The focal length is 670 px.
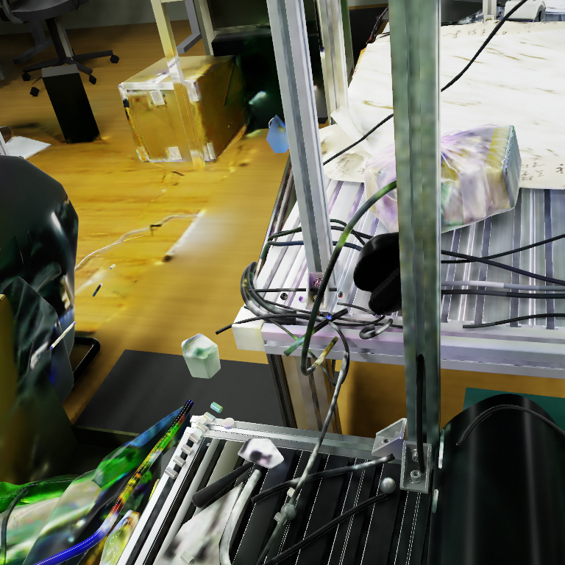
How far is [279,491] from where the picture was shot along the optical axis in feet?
2.27

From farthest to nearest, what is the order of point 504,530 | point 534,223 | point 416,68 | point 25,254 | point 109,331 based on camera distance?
point 109,331 > point 25,254 > point 534,223 > point 504,530 > point 416,68

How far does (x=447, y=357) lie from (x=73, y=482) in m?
0.62

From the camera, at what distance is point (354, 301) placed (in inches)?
33.70

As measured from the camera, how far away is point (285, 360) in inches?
44.62

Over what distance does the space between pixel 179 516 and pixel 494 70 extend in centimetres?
111.0

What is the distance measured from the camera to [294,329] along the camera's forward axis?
83.2 cm

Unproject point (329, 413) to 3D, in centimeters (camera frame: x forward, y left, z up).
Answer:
(72.9, -5.2, -14.2)

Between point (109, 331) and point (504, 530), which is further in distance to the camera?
point (109, 331)

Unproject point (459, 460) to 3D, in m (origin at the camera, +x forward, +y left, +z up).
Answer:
(0.627, -0.166, -0.167)

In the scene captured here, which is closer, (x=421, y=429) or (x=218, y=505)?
(x=421, y=429)

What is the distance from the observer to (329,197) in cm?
107.7

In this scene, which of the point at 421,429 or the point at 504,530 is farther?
the point at 421,429

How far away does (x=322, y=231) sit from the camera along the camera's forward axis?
2.680ft

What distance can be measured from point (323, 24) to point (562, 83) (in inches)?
19.33

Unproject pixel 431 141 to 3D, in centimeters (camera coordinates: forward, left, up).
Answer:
(47.3, -10.5, 10.0)

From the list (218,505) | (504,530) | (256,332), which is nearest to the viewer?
(504,530)

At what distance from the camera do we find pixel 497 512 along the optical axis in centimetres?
56.7

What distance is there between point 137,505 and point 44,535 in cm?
13.3

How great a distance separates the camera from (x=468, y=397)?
751 millimetres

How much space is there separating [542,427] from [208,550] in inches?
13.52

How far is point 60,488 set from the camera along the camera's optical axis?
3.493 ft

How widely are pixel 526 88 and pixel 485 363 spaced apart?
2.411ft
